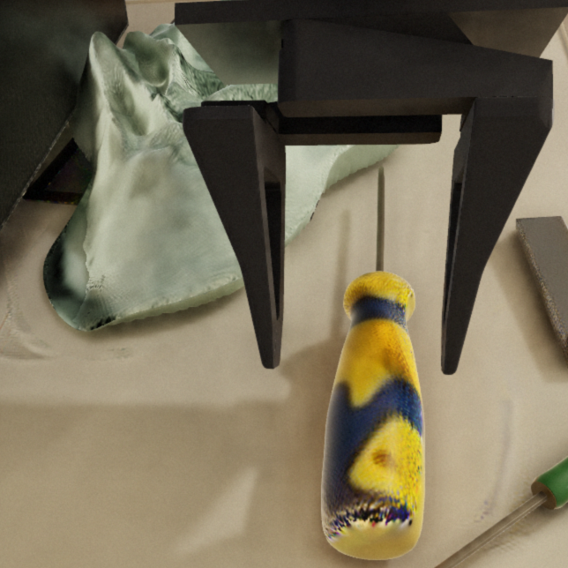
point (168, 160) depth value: 13.7 inches
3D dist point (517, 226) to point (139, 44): 8.8 inches
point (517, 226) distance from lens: 13.4 inches
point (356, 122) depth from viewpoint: 10.1 inches
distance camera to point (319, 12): 8.4 inches
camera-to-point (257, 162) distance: 8.5 inches
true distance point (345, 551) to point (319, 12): 5.8 inches
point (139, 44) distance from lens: 17.0 inches
